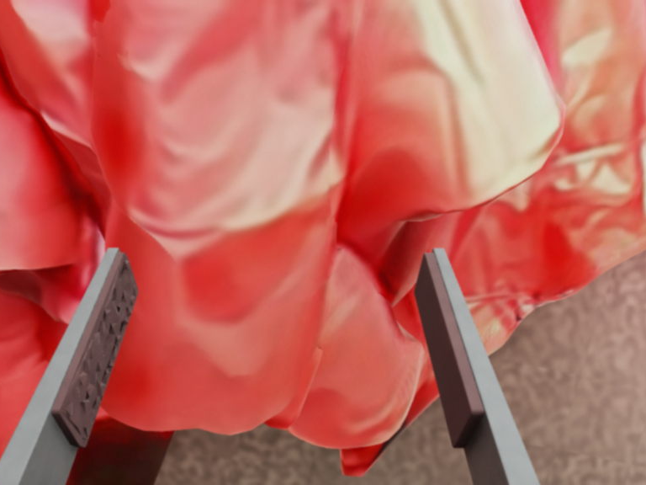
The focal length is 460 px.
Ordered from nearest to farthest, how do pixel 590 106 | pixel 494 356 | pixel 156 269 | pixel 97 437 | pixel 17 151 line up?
pixel 156 269 → pixel 17 151 → pixel 590 106 → pixel 97 437 → pixel 494 356

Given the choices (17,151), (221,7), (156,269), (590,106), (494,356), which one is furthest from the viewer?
(494,356)

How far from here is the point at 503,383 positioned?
0.404 m

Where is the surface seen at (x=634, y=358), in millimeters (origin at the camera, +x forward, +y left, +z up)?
(409, -268, -100)

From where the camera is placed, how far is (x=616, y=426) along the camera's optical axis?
0.417m

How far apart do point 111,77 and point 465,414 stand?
169mm

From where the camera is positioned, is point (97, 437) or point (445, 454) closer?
point (97, 437)

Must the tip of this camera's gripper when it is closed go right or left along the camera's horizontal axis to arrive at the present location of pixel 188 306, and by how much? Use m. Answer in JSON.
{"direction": "left", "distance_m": 0.036}

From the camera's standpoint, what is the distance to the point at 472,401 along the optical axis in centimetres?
10.9

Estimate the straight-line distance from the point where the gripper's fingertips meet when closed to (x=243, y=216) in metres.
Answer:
0.035

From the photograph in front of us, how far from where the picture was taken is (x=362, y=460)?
27.5 centimetres

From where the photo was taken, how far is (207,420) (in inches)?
7.75

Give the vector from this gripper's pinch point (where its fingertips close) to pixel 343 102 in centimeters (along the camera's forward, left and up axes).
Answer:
(3.1, -2.3, 6.5)

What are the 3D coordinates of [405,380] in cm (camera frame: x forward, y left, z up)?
(26.9, -4.7, -8.0)

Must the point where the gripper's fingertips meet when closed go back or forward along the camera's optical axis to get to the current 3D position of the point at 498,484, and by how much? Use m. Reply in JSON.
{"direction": "back", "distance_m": 0.050}

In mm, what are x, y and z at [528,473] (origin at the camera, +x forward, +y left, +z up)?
(97, -42, -48)

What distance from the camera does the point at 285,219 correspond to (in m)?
0.180

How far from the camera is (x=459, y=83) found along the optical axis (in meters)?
0.192

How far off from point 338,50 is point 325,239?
0.244ft

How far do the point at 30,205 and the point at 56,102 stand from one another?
48 millimetres

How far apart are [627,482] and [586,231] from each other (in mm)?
272

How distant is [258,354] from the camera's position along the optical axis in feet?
0.639

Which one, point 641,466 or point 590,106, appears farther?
point 641,466

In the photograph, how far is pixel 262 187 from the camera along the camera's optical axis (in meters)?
0.174

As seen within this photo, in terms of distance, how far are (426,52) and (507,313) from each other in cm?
21.8

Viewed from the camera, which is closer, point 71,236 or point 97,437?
point 71,236

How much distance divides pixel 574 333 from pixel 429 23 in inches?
12.56
